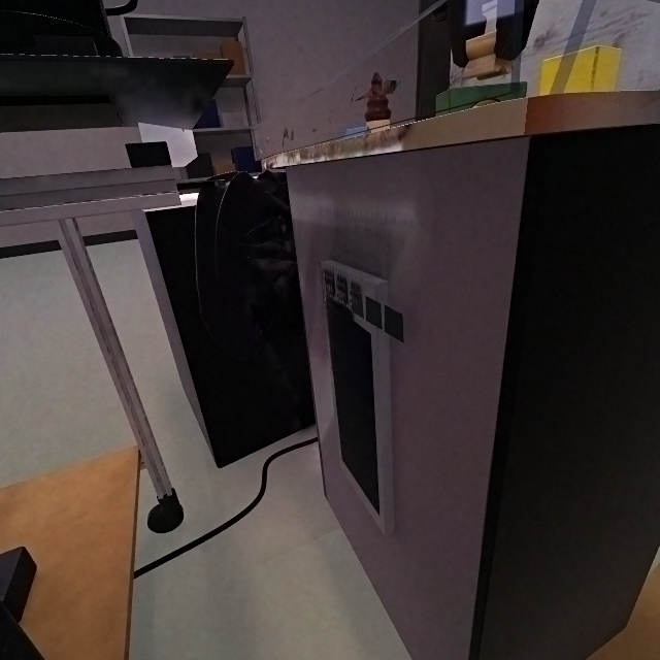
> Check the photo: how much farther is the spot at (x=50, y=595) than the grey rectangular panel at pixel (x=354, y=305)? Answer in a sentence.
The spot at (x=50, y=595) is farther by 5.0 cm.
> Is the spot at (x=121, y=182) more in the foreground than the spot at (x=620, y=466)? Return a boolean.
true
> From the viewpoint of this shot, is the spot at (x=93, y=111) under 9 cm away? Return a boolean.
false
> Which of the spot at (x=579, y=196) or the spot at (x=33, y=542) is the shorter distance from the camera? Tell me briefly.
Closer: the spot at (x=579, y=196)
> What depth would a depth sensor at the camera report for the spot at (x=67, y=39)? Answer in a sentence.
That's 16.2 cm.
